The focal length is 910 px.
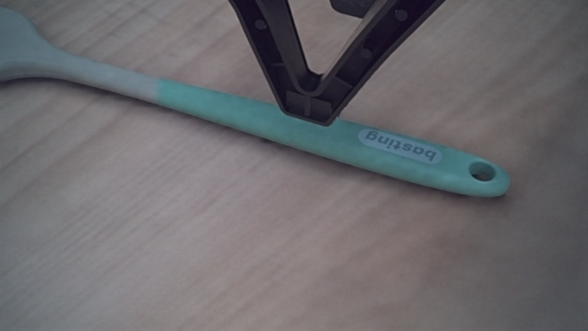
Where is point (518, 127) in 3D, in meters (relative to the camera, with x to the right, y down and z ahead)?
(0.069, -0.012, 0.282)

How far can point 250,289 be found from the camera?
0.23 metres

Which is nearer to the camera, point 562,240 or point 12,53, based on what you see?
point 562,240

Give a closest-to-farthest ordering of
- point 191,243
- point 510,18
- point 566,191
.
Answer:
point 191,243 → point 566,191 → point 510,18

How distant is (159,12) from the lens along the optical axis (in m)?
0.31

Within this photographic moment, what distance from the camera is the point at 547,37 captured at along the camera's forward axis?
0.32 m

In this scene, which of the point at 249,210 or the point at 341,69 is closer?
the point at 341,69

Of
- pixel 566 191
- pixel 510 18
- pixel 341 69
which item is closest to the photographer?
pixel 341 69

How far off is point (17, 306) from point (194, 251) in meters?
0.05

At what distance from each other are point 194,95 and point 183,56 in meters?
0.03

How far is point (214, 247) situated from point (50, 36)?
105mm

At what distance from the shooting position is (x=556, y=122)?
0.934ft

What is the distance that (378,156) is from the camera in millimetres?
259

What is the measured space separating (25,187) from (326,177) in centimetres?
8.5

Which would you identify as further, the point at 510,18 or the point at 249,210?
the point at 510,18

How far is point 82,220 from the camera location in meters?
0.25

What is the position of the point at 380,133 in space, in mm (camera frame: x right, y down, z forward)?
(25, -9, 265)

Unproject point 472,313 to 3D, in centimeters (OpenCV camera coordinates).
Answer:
(4.6, 3.8, 23.3)

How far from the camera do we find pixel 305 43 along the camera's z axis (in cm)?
30.6

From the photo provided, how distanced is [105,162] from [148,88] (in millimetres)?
27

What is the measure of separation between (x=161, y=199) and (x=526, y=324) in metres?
0.10

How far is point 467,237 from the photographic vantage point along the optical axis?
0.821 feet

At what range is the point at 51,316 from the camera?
225 mm
